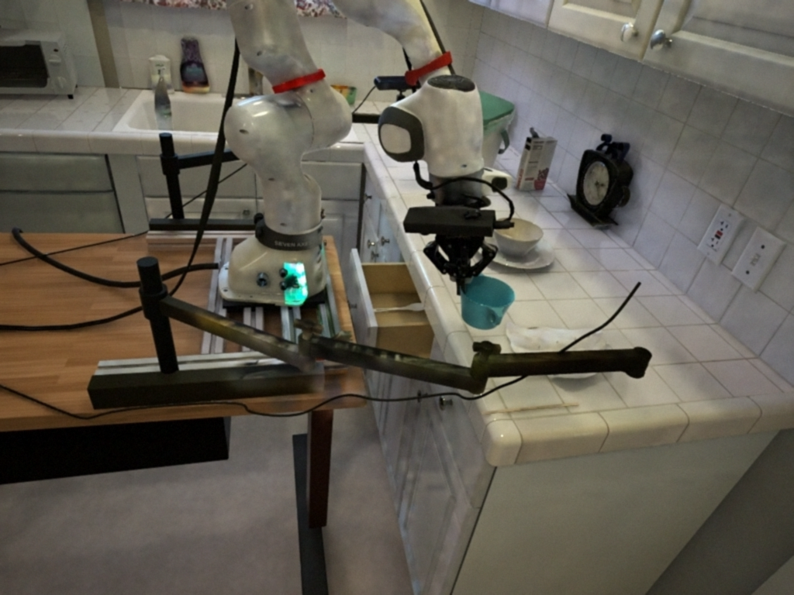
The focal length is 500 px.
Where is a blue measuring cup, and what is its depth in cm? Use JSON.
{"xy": [497, 296], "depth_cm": 91.2}
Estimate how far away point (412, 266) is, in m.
1.211
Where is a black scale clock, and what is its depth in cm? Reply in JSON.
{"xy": [598, 202], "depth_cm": 142.8}
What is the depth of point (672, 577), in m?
1.263
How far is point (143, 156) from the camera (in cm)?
168.4
